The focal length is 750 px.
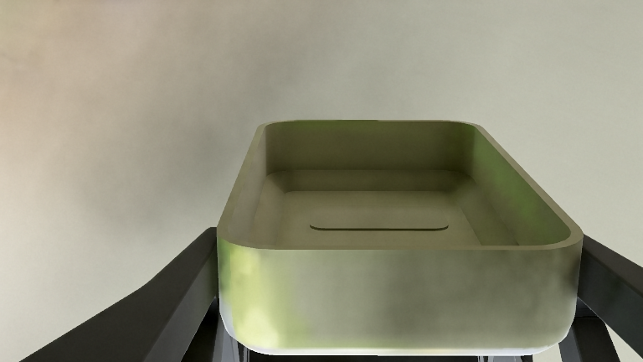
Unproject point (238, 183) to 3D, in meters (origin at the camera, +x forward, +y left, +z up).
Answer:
(0.164, 0.018, 0.000)

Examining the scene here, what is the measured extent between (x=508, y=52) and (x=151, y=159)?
386mm

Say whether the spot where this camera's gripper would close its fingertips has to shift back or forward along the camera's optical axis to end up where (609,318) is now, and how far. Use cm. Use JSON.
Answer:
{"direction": "back", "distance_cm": 2.9}

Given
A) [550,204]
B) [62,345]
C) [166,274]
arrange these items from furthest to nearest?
[550,204], [166,274], [62,345]

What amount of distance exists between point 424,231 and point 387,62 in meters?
0.573

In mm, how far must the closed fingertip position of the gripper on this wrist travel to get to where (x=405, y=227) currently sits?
44

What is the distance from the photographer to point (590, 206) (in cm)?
80.3

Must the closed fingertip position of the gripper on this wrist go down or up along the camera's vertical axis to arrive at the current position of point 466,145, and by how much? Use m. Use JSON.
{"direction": "up", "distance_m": 0.025}

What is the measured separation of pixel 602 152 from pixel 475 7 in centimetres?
20.6

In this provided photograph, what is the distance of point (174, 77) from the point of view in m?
0.764

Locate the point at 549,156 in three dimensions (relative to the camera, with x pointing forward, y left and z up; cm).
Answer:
(78.3, -23.9, 2.6)

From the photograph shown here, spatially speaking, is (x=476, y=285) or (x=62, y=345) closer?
(x=62, y=345)

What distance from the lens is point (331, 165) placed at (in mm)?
233

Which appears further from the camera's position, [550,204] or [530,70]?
[530,70]

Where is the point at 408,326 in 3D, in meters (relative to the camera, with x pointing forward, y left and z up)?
(0.130, -0.015, -0.025)

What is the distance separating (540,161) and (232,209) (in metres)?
0.686

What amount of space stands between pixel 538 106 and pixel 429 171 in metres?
0.567

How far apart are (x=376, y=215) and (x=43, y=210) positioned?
699 millimetres

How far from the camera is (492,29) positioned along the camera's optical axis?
0.736 metres

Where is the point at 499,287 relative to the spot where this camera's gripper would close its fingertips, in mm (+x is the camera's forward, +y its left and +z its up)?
(-25, -17, -4)

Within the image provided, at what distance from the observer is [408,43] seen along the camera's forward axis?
2.438ft

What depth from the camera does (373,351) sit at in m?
0.133

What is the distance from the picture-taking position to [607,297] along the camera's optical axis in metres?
0.124

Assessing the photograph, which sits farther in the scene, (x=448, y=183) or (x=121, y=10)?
(x=121, y=10)

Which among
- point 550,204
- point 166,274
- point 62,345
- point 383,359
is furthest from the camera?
point 383,359

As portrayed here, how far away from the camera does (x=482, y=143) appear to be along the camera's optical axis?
8.30 inches

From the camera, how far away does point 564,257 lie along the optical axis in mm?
128
